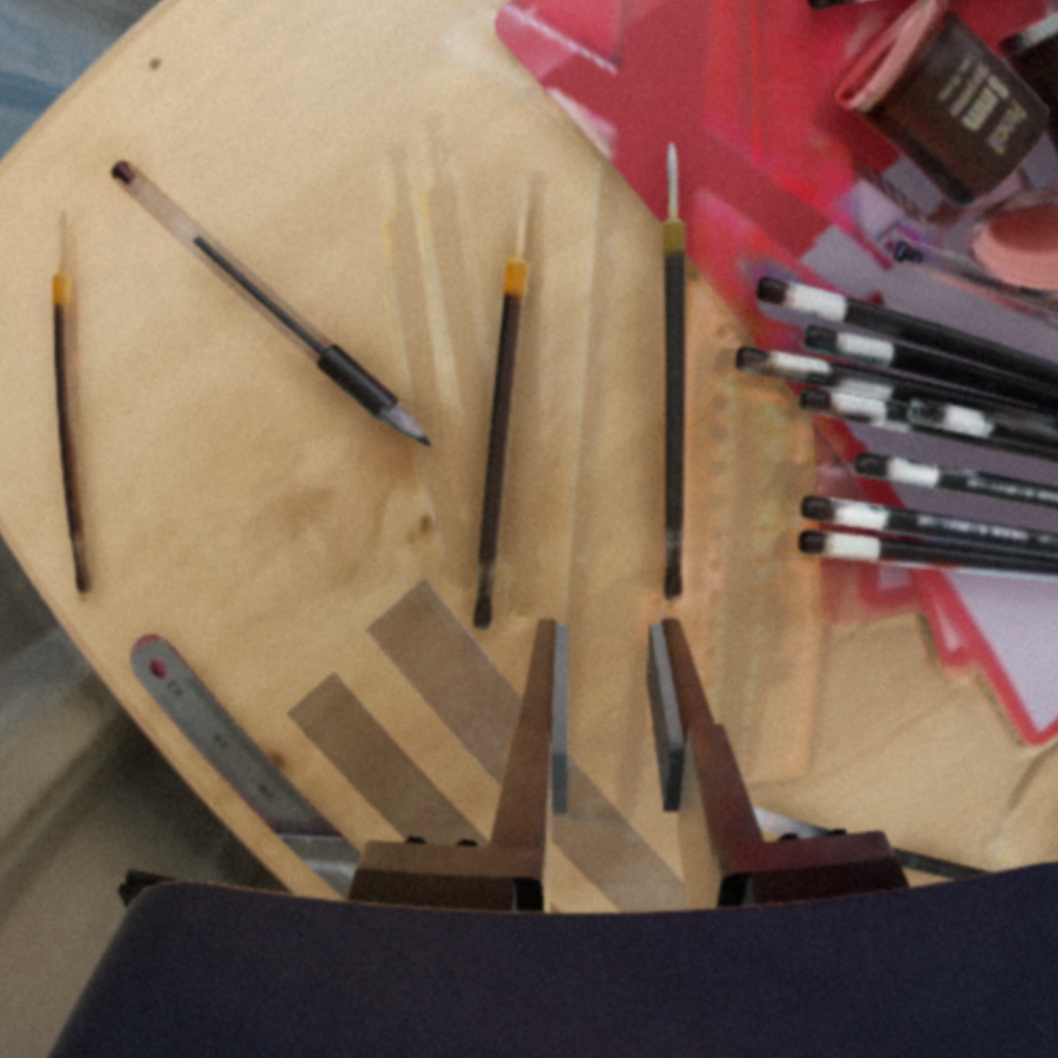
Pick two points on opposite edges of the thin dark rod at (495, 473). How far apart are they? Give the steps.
True size ≈ 12.7 cm
Endpoints: (480, 629), (525, 187)
Size in pixels = √((525 - 480)² + (629 - 187)²) = 444 px
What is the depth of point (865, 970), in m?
0.078
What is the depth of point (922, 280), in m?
0.201
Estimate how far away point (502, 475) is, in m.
0.217
